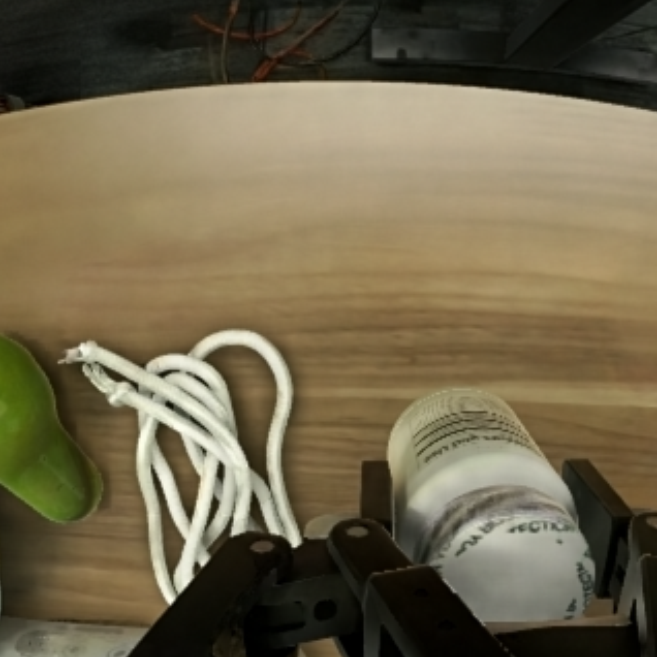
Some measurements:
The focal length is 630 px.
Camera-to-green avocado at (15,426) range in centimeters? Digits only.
22.6

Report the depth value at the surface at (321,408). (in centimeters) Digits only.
26.4

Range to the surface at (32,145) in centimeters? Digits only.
24.7

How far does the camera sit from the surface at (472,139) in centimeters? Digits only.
24.0

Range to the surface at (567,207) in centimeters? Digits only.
24.3

